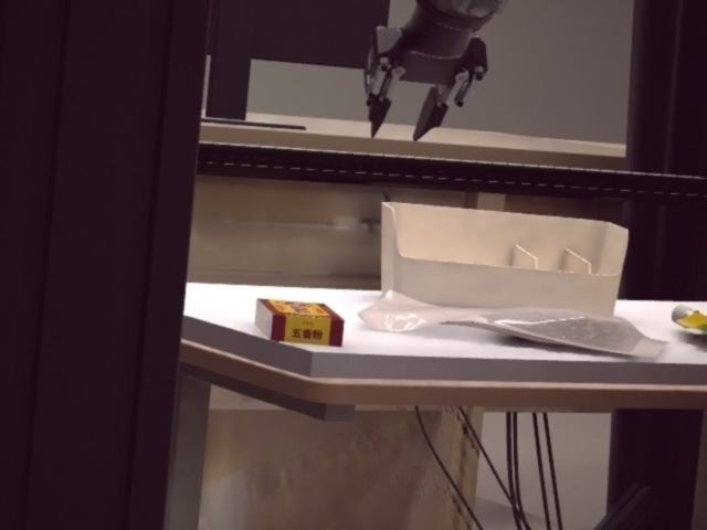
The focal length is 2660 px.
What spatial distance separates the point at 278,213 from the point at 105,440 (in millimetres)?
2881

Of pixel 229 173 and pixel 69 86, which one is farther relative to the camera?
pixel 229 173

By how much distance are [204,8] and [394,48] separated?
3.705ft

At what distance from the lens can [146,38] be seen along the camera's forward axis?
0.935 m

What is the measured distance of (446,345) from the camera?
2.224 metres

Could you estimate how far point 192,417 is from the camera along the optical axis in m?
2.378

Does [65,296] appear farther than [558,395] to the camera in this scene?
No

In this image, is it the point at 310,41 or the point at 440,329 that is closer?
the point at 440,329

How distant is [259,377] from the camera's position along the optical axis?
2.114m

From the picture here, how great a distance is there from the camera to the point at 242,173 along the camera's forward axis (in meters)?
3.370

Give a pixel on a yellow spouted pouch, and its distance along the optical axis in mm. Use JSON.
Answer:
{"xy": [698, 318], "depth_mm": 2520}

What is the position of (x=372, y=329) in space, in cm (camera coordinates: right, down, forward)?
(1.7, 5.6, 229.2)

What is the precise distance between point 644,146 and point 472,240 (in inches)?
50.62

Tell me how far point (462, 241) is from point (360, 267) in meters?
1.255

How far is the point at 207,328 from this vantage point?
7.261 feet

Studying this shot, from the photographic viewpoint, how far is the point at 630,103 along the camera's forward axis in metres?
3.796

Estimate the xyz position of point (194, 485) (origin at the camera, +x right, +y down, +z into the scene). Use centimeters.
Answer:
(-14.2, 19.8, 238.7)

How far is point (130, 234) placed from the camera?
3.086ft
